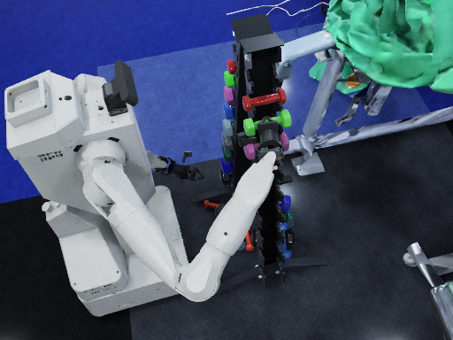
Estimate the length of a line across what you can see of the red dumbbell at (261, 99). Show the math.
True span ≈ 14.6 cm
Endpoints: (242, 104), (285, 95)
Span in pixels = sqrt((285 - 242)^2 + (104 - 95)^2) = 44 px
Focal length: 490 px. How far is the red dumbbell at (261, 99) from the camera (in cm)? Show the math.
Distance = focal length * true span / span in pixels = 490 * 14.6 / 44 = 162.6 cm
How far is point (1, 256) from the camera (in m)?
2.55
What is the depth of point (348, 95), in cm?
303.2
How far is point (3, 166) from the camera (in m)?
2.89
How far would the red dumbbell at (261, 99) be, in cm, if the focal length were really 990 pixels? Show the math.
Distance = focal length * true span / span in pixels = 990 * 14.6 / 44 = 328.5 cm
